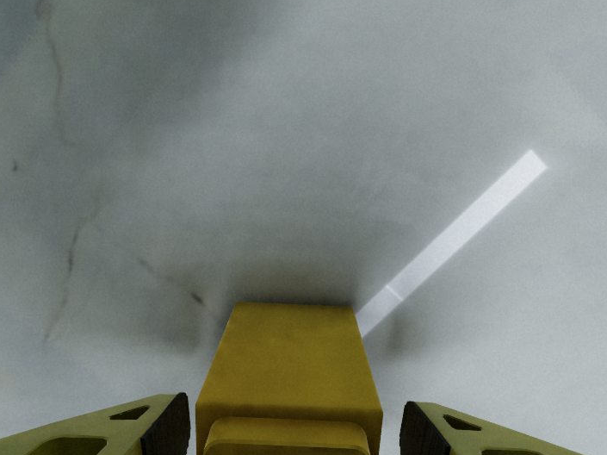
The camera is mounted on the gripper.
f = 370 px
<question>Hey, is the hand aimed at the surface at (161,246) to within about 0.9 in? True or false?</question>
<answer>false</answer>
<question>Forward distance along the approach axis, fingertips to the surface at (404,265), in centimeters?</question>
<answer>1.7 cm</answer>
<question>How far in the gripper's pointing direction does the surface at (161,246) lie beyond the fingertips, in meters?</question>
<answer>0.017 m</answer>
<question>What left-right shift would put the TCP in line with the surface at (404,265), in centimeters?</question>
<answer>2.8 cm right</answer>
